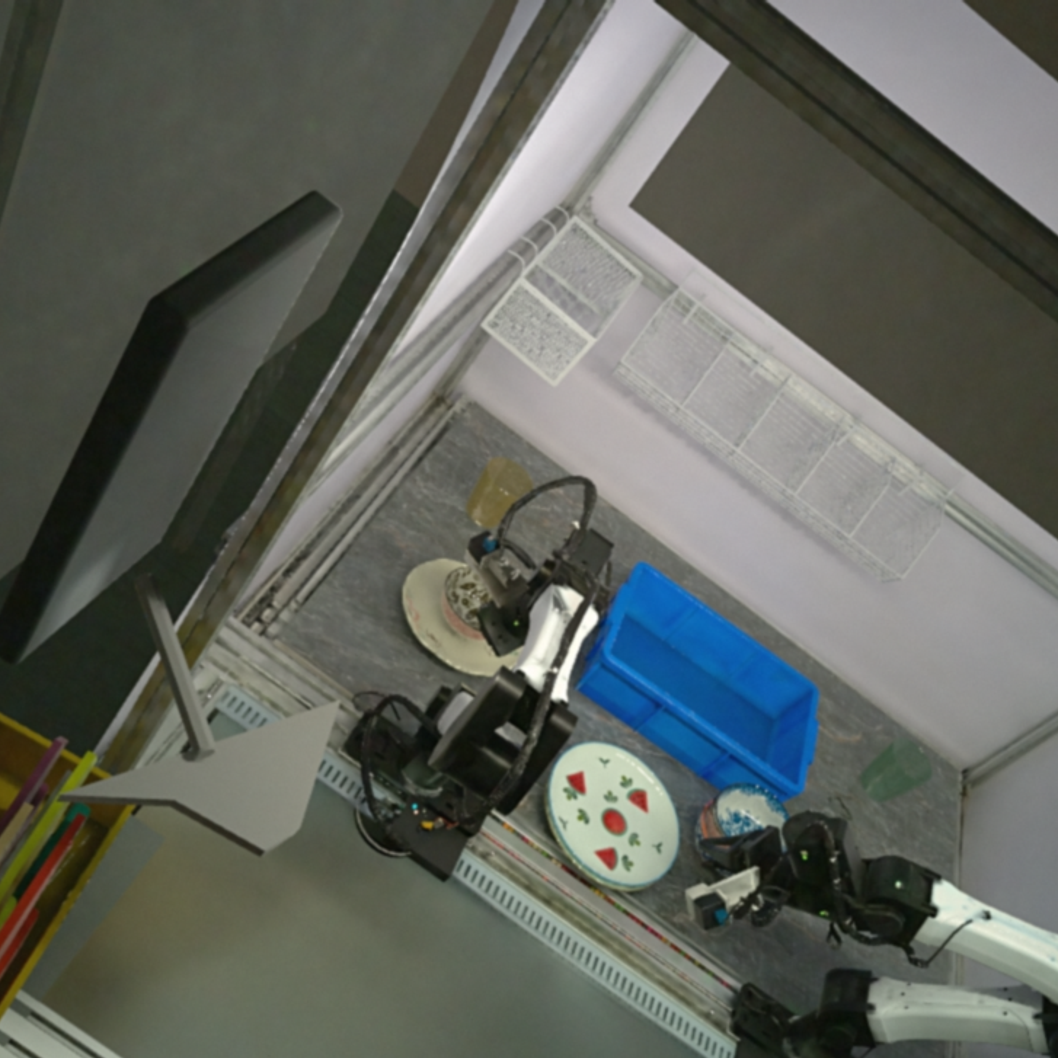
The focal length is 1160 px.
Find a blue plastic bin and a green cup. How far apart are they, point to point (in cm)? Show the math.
Blue plastic bin: pixel (703, 664), depth ≈ 188.7 cm
Green cup: pixel (887, 779), depth ≈ 188.0 cm
Offset across the image ≈ 34.9 cm
Depth offset = 188.7 - 188.0 = 0.7 cm
Straight-line distance = sqrt(offset across the image^2 + depth offset^2) = sqrt(34.9^2 + 0.7^2) = 34.9 cm
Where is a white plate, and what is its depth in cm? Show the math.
Location: (623, 820)
Opposite edges: (569, 748), (656, 880)
Span in the image = sqrt((656 - 569)^2 + (880 - 748)^2) = 158 px
Physical span ≈ 20.7 cm
Depth = focal length * physical span / span in the image = 1160 * 20.7 / 158 = 152.0 cm
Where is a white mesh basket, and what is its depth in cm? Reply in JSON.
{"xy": [585, 335], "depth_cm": 159.8}
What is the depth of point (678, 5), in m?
0.630
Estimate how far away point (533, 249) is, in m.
1.640
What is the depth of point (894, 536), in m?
1.905
